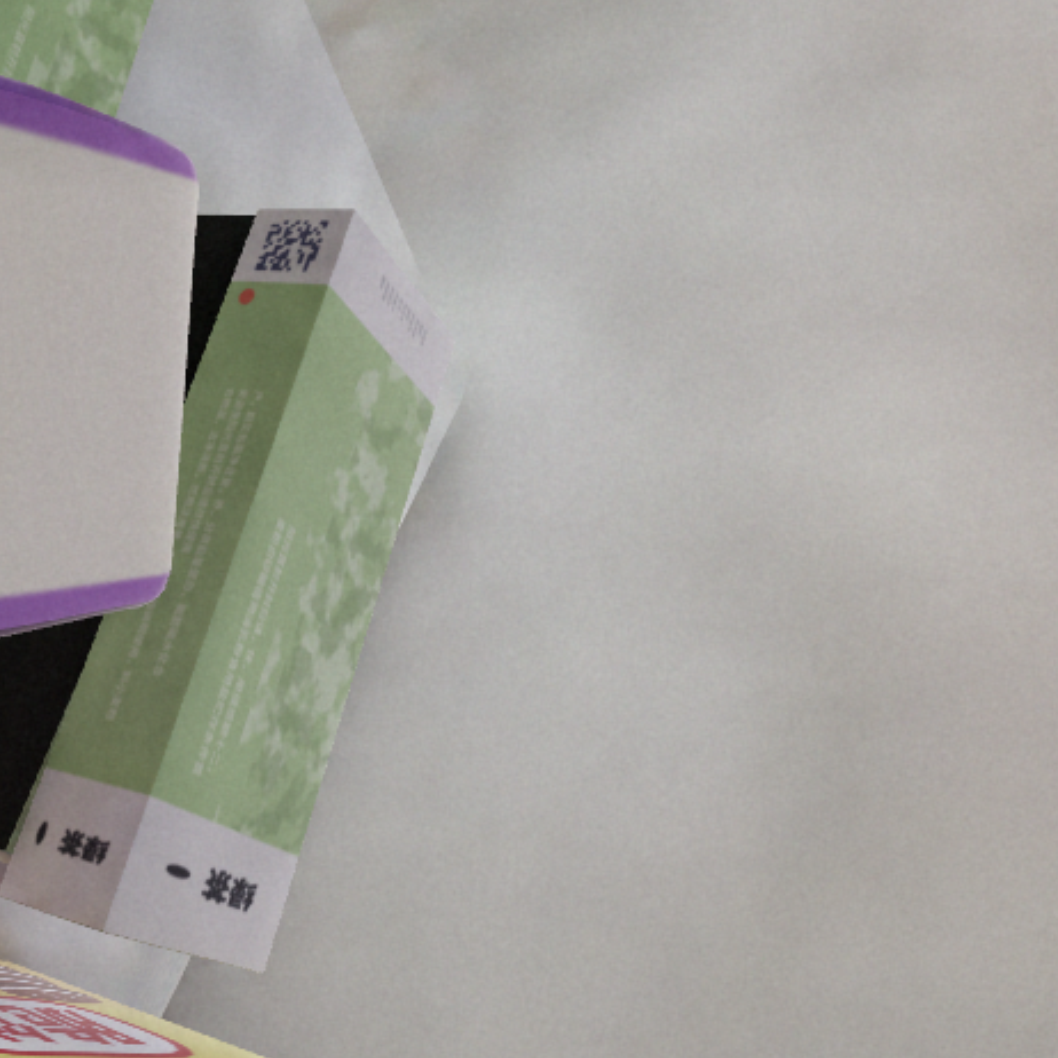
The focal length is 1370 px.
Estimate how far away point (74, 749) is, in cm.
31.8
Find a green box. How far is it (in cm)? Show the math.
Location: (358, 376)
Edge pixels: (129, 938), (367, 224)
Size in pixels = √((367 - 129)² + (938 - 224)²) = 753 px
Physical size ≈ 18.4 cm
Distance from the camera = focal length · physical size / size in pixels = 1370 · 18.4 / 753 = 33.5 cm
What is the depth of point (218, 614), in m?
0.321
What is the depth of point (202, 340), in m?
0.371
